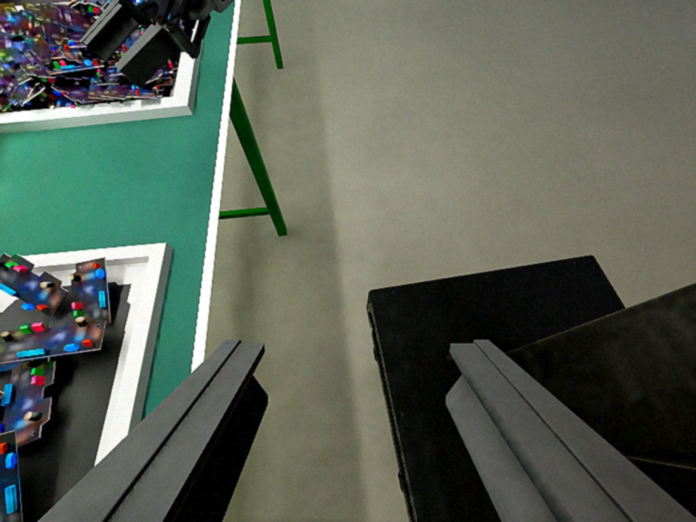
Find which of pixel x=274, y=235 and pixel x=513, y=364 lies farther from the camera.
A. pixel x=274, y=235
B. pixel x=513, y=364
A
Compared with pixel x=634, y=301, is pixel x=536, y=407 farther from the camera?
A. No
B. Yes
A
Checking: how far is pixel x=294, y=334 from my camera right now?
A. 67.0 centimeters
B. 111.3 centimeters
B
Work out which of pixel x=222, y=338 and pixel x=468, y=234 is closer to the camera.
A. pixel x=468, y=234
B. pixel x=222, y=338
B
